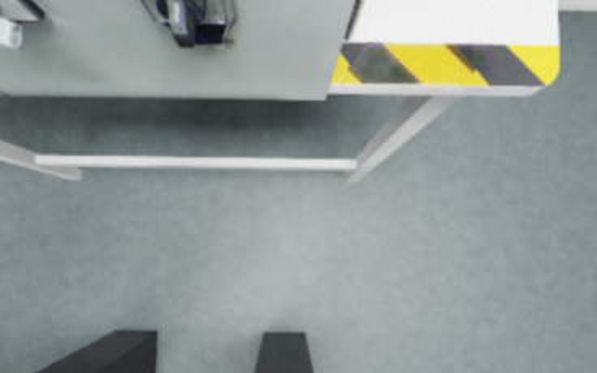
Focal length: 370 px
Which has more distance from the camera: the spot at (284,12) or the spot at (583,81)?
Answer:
The spot at (583,81) sits farther back.
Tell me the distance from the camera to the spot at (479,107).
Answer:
Roughly 1.35 m.
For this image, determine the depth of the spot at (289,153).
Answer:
About 1.30 m.
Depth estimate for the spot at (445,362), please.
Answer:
Looks like 1.21 m.
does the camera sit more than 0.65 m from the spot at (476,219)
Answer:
yes
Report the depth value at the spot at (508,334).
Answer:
It's about 1.23 m away.
